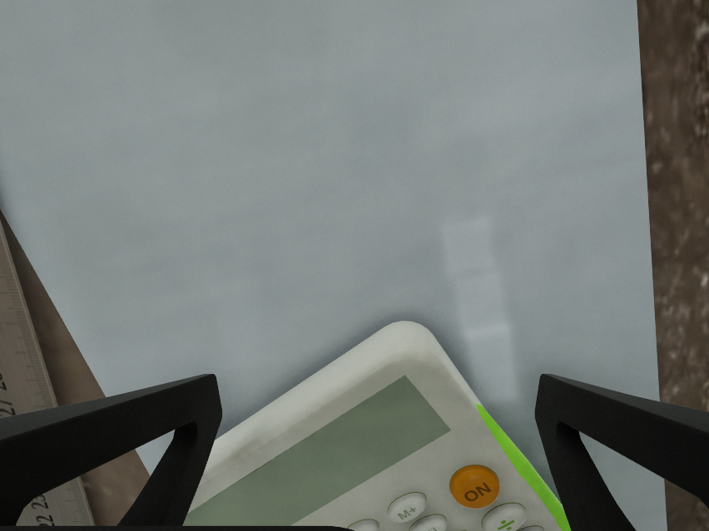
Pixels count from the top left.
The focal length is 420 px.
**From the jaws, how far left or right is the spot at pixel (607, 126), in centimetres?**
Right 6.4 centimetres

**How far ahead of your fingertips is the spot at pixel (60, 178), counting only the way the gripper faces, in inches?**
About 1.0 inches

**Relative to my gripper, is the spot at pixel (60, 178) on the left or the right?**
Left

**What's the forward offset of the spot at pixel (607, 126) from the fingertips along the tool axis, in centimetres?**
About 2.8 centimetres

